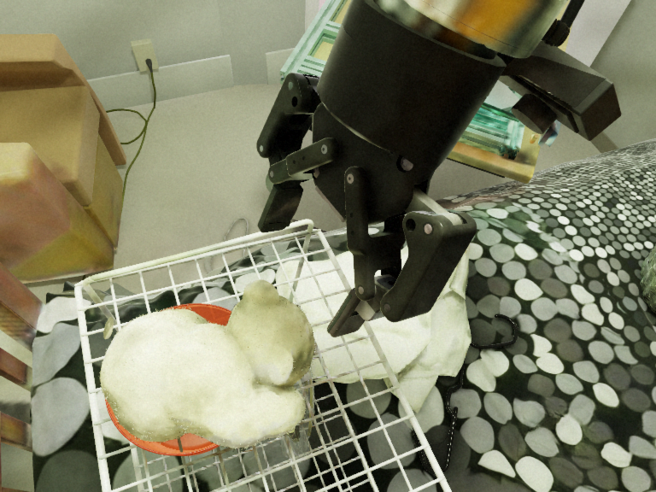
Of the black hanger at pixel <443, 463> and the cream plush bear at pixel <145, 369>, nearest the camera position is the cream plush bear.
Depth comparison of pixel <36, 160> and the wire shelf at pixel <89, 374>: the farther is pixel <36, 160>.
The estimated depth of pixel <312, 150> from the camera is 253 mm.
